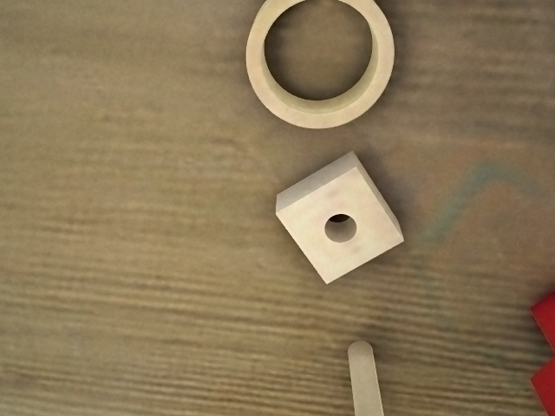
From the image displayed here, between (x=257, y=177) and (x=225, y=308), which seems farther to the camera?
(x=225, y=308)

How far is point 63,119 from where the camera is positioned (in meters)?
0.206

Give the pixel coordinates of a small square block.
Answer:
(306, 213)

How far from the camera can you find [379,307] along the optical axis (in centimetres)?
23.2

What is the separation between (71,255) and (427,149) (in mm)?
123

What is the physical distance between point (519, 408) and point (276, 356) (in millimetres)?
94

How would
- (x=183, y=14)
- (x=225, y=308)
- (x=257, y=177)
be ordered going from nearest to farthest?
(x=183, y=14)
(x=257, y=177)
(x=225, y=308)

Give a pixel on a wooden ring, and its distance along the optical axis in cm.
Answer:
(261, 74), 18.3 cm

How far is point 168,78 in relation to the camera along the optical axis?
0.655 ft

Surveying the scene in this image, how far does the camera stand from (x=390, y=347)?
0.783 ft

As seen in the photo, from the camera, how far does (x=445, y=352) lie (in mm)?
239

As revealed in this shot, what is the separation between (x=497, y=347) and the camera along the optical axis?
0.238 m

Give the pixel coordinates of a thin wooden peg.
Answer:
[363,375]

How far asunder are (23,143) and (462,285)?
152mm

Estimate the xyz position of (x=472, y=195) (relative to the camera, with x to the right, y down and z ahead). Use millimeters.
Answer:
(62, -4, 213)

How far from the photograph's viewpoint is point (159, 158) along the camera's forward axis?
21.0cm

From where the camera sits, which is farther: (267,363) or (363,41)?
(267,363)

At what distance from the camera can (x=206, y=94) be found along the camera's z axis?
0.661 ft

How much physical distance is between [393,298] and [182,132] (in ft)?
0.301

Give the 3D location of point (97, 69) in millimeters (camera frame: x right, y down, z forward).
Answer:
(-54, -41, 199)
